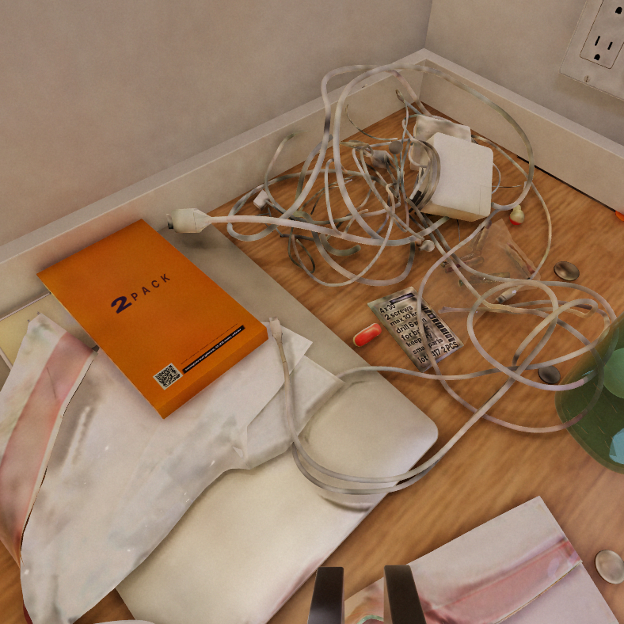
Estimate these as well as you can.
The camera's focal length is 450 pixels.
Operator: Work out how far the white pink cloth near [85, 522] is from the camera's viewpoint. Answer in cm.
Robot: It's about 28.2cm away.
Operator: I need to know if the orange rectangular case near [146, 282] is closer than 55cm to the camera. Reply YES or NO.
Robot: YES
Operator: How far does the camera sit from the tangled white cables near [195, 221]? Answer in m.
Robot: It's roughly 0.396m from the lens.
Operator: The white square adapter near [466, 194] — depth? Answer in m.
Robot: Roughly 0.432m from the viewpoint.
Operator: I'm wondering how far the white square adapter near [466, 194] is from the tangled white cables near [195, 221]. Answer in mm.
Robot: The distance is about 254mm.
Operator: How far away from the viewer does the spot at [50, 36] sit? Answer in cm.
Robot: 31.4cm, roughly.
